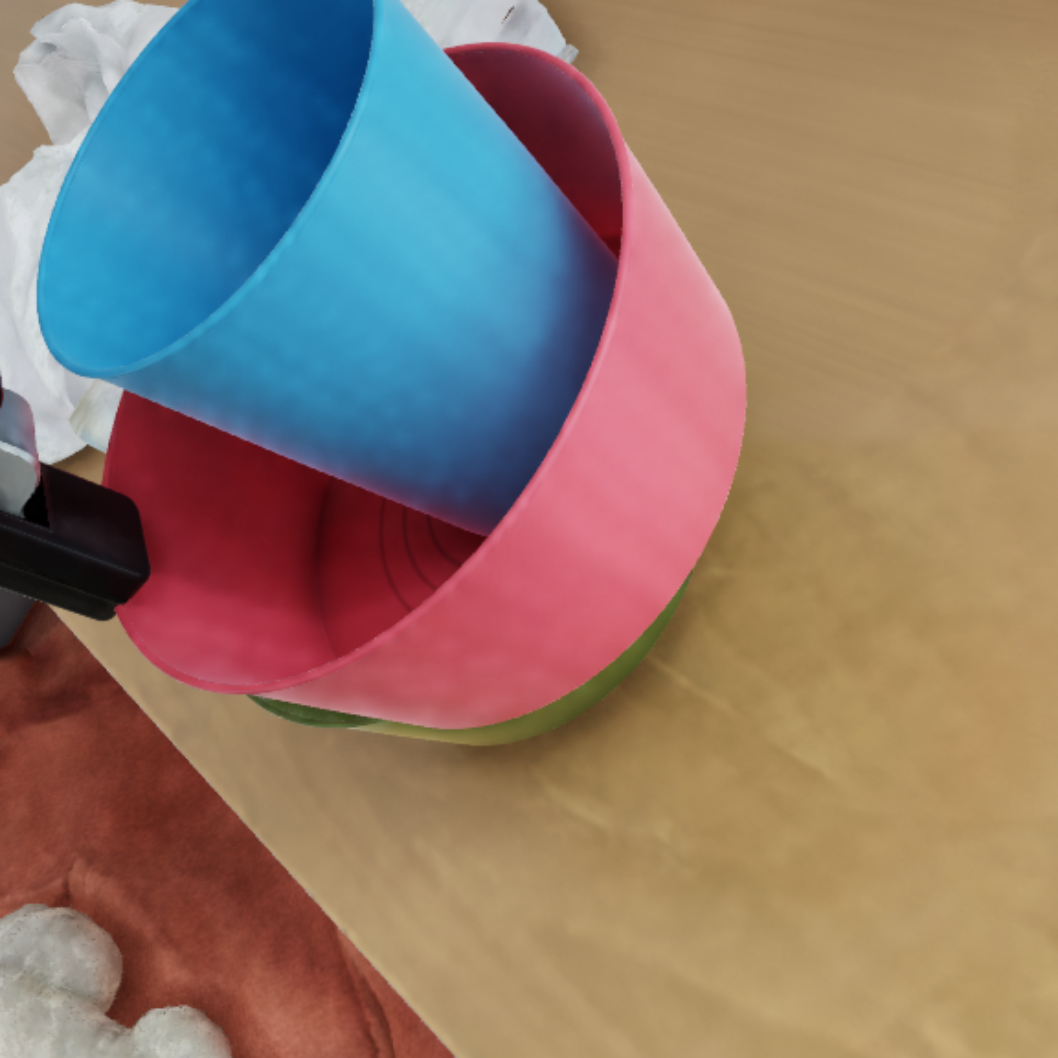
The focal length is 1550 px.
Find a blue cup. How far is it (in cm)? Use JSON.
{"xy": [267, 146], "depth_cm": 27.0}
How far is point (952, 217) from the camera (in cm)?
31.7
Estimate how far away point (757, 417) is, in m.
0.332
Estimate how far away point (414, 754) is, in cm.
36.3
